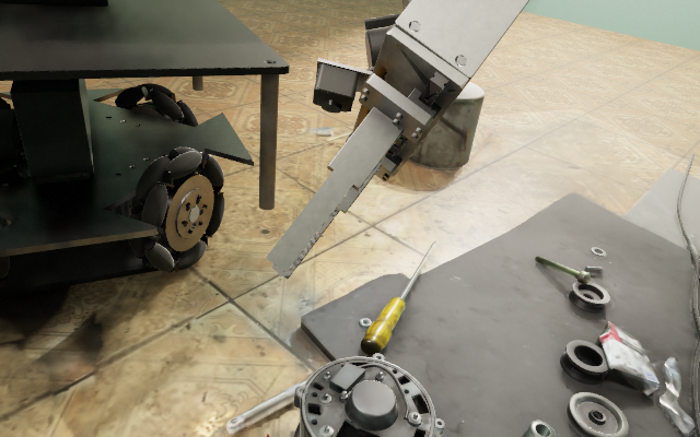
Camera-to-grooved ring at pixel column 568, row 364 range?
About 0.635 m
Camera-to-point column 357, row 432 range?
About 0.464 m
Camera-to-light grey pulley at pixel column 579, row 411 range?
About 0.578 m
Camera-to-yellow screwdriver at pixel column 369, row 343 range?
About 0.606 m
